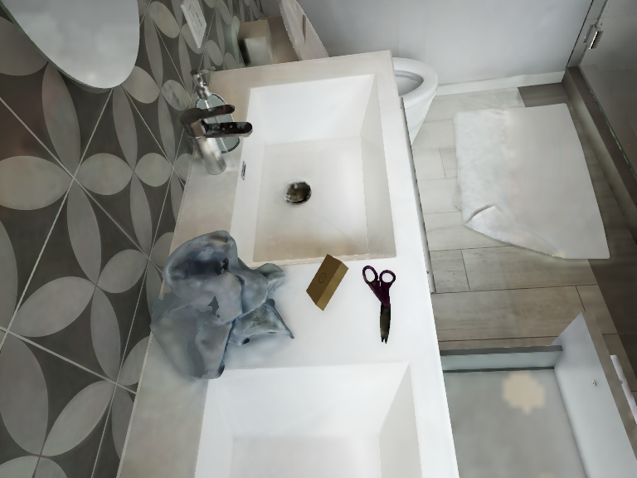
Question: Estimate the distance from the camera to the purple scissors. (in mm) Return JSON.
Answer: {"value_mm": 683}

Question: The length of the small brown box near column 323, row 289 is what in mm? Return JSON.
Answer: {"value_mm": 83}

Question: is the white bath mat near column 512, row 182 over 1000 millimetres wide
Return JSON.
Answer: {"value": false}

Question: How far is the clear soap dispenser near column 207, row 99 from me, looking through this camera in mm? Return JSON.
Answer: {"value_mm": 888}

